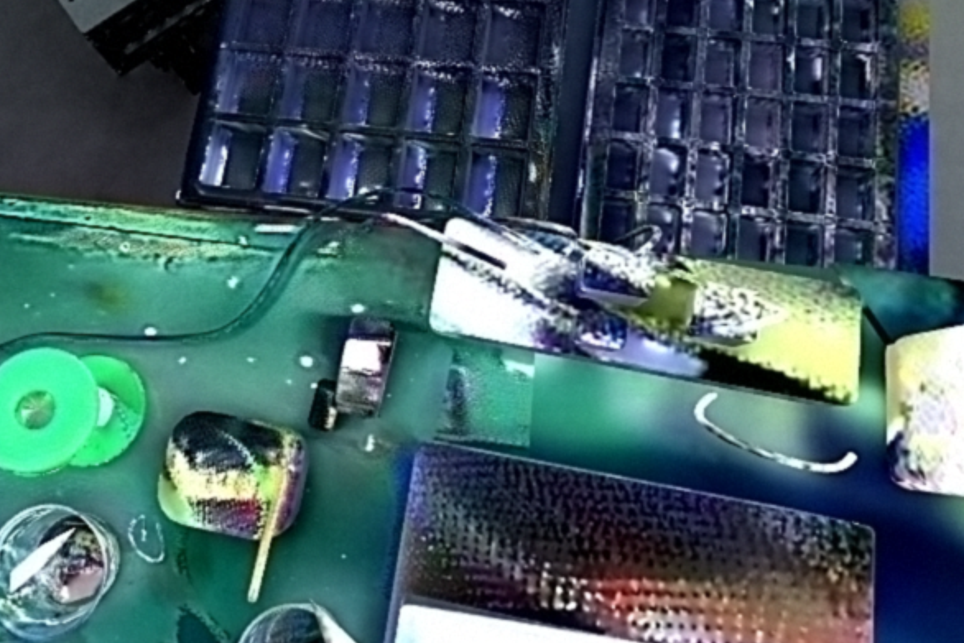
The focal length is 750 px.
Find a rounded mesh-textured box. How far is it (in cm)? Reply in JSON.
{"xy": [209, 462], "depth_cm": 49.4}
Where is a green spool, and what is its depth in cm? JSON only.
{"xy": [102, 400], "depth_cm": 51.9}
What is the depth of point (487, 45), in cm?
75.1
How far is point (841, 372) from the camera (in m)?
0.485
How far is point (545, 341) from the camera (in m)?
0.501
